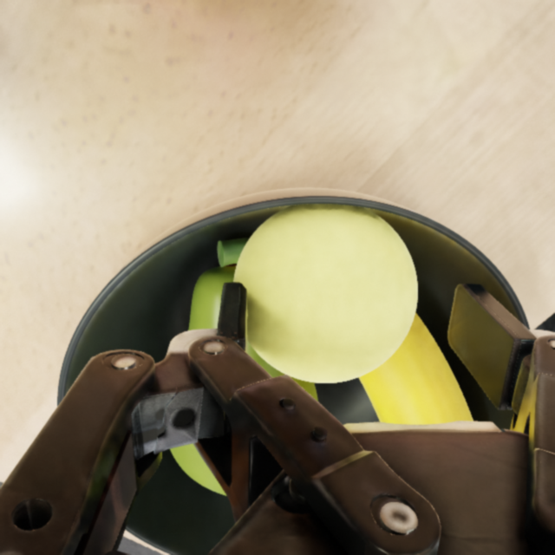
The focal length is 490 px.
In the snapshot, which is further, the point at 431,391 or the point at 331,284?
the point at 431,391

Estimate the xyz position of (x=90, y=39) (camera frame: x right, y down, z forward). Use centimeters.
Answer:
(-6.6, -8.4, 17.4)

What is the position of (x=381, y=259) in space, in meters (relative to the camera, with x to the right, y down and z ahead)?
(0.029, -0.005, 0.137)

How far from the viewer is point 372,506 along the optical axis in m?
0.067

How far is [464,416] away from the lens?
0.610ft

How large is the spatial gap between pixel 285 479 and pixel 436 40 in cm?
17.1

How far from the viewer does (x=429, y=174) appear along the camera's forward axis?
0.208m

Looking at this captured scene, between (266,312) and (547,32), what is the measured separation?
155 millimetres

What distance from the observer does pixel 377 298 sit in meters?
0.135

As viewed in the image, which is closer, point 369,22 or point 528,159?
point 369,22

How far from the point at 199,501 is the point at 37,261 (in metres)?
0.128

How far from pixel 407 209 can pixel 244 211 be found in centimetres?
4.8

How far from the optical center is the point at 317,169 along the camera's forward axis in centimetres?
20.2

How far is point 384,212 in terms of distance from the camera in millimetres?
170

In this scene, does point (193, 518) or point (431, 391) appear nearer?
point (431, 391)

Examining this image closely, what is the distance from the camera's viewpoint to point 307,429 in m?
0.081

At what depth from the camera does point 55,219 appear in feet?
0.661

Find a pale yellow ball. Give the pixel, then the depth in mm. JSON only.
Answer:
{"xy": [339, 273], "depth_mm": 133}
